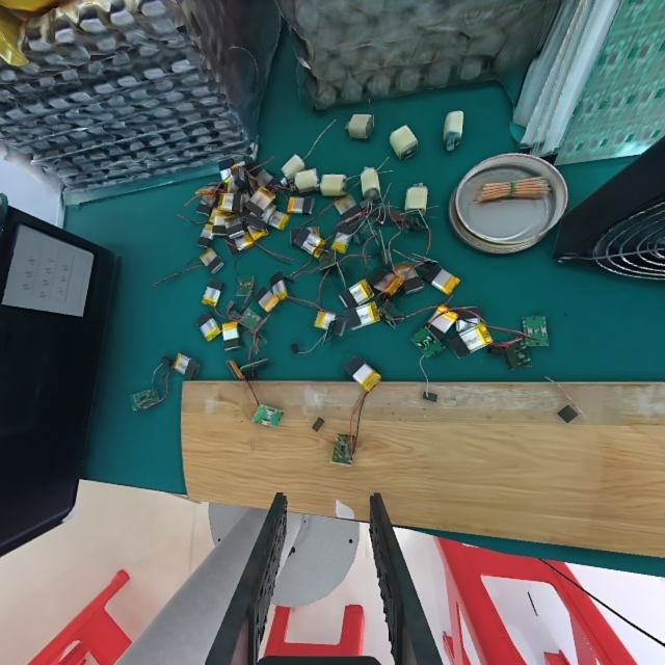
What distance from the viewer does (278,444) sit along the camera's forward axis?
0.211m

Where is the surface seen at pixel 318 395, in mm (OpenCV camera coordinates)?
(-14, 61, 210)

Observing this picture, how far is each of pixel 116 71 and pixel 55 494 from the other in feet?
1.420

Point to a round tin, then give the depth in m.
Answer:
[517, 209], 0.203 m

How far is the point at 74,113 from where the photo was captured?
238mm

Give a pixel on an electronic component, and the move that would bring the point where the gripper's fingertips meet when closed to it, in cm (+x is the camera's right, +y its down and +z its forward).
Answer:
(368, 380), offset (3.6, -6.0, 7.6)

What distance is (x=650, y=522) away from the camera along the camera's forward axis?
0.501 ft

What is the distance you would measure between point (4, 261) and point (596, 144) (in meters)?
0.546

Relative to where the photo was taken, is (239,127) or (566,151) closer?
(566,151)

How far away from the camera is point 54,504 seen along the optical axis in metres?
0.233

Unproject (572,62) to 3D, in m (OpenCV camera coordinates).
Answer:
(0.185, -0.208, 0.166)

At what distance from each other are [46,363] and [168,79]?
0.313 m

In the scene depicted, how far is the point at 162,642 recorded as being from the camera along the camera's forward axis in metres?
0.303

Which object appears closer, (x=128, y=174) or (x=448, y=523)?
(x=448, y=523)

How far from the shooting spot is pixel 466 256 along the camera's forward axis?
0.209 meters

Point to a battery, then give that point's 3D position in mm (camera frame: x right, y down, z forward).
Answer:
(210, 325), at (-141, -8, 249)

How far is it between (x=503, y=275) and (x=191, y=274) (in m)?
0.342

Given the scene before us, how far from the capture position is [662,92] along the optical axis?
0.544 ft

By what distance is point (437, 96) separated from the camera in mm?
236

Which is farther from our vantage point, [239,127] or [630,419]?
[239,127]
